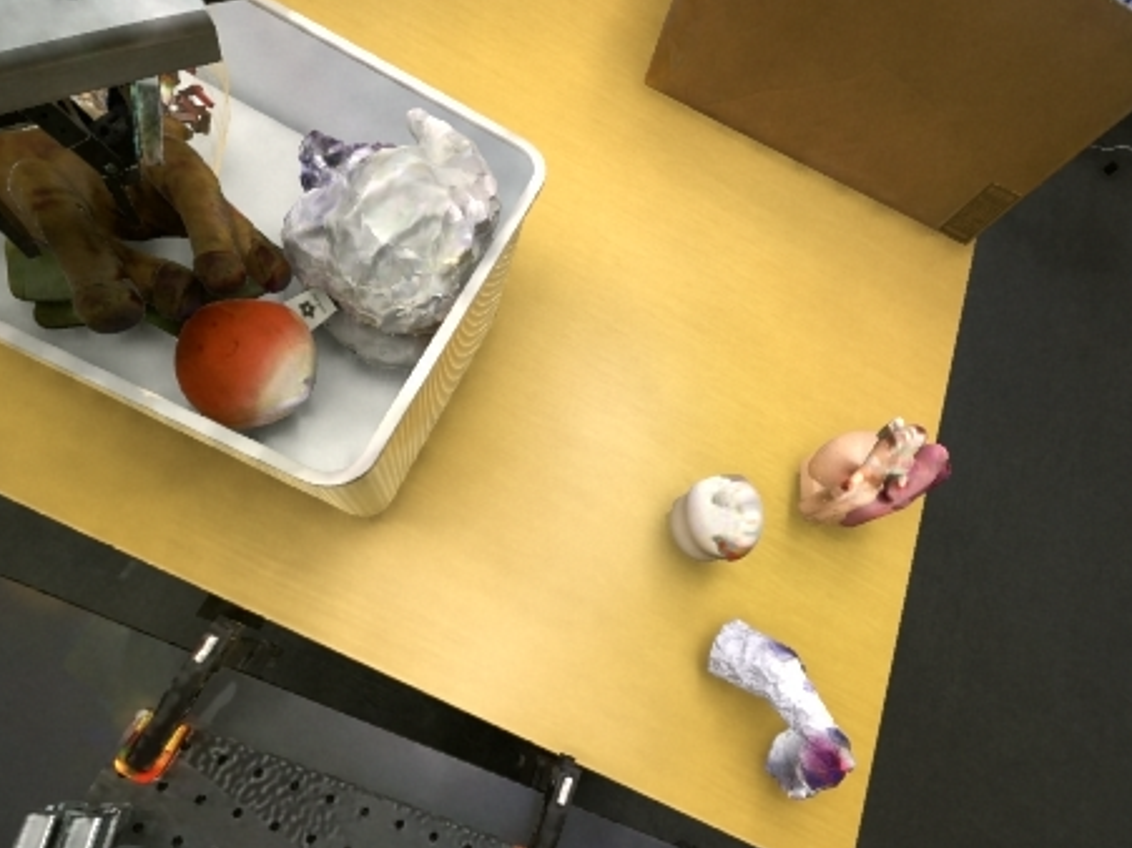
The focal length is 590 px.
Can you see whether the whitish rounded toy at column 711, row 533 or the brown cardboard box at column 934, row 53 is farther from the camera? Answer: the brown cardboard box
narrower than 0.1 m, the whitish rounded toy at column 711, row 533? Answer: yep
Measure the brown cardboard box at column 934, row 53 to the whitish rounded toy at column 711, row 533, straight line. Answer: 0.553 m
